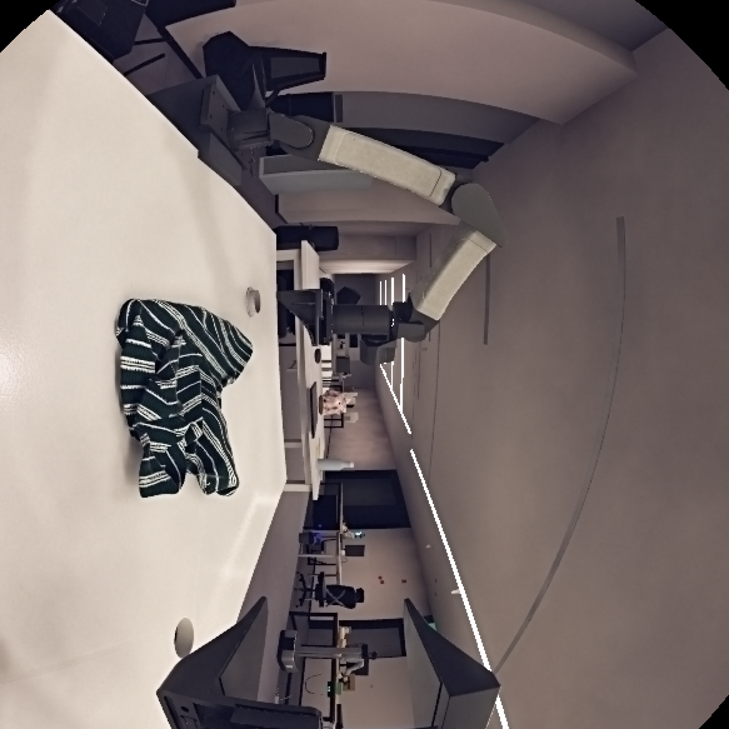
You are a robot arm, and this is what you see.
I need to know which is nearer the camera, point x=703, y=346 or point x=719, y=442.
point x=719, y=442
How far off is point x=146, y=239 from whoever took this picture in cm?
about 25.7 cm
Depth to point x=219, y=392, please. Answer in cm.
about 43.5 cm
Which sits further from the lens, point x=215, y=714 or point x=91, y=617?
point x=91, y=617
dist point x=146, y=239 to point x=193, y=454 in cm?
about 22.1 cm
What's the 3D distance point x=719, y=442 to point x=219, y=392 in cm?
about 197.2 cm
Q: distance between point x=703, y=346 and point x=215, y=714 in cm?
about 201.5 cm
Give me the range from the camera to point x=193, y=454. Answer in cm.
about 30.3 cm
